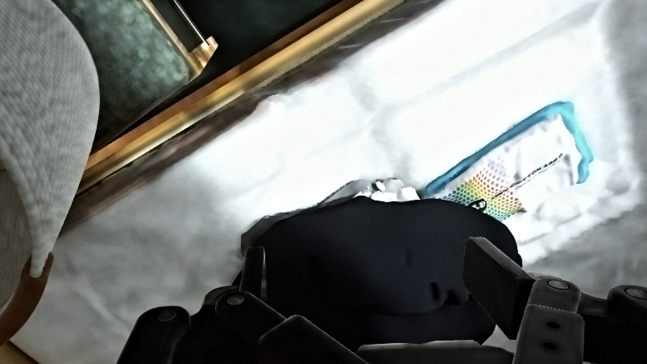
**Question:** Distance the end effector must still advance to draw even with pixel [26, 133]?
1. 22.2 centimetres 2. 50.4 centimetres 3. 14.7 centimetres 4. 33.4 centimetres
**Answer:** 3

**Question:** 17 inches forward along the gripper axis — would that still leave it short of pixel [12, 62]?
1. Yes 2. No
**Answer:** 2

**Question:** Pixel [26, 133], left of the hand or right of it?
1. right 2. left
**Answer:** 2

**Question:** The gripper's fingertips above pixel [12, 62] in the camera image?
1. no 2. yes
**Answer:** 1

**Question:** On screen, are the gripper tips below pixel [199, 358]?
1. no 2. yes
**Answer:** 1

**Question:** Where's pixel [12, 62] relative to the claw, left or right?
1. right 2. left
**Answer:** 2

